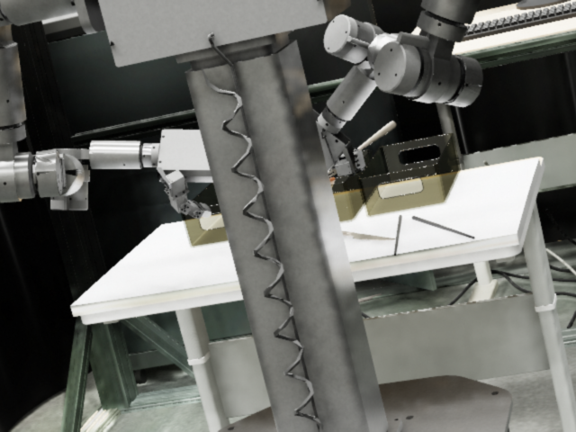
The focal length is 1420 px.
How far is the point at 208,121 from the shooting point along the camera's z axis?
2.017 m

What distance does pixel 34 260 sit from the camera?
4.139 metres

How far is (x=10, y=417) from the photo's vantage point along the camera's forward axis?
4.049 m

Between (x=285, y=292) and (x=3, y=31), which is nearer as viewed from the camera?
(x=285, y=292)

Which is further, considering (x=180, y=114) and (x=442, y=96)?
(x=180, y=114)

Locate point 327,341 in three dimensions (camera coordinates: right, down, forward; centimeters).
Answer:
(5.7, 18.3, 206.9)

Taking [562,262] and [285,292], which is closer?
[285,292]

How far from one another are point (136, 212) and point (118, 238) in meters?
0.098

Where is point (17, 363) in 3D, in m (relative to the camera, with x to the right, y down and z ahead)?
(-0.781, 0.425, 4.109)

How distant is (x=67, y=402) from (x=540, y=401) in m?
1.266

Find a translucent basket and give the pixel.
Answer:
[391, 177]

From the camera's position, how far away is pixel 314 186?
2044 mm

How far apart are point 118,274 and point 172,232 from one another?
261 millimetres

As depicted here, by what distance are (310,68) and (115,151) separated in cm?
175.9

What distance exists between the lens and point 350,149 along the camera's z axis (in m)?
2.375

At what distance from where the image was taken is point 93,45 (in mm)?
3764

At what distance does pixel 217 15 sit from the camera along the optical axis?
195.2 cm

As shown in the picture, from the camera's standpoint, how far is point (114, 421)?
386.6cm
